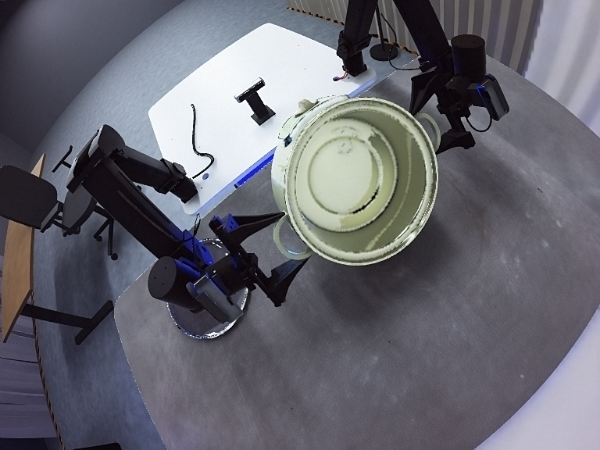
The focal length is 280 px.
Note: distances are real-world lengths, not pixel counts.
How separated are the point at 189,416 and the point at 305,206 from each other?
1.785 ft

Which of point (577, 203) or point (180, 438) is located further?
point (180, 438)

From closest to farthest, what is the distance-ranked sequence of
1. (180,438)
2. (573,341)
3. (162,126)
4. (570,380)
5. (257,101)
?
(570,380), (573,341), (180,438), (257,101), (162,126)

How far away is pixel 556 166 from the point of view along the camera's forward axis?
1.462ft

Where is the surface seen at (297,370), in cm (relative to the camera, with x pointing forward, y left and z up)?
(48.4, 0.5, -27.9)

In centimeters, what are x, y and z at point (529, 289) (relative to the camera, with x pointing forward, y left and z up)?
(39.5, -43.7, -12.3)

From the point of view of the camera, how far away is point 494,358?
376 mm

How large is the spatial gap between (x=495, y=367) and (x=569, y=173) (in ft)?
1.56

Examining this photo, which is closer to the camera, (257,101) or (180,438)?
(180,438)

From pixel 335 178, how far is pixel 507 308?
15.89 inches

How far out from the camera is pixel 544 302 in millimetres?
373

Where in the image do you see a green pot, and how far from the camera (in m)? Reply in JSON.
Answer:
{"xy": [358, 213], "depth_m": 0.482}

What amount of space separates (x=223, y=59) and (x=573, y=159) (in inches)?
49.98

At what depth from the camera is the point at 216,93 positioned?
2.976 ft

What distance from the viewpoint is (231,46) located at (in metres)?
1.04

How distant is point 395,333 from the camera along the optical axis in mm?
457

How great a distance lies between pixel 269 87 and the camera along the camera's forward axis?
2.687 ft

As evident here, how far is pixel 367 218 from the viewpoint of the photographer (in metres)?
0.49
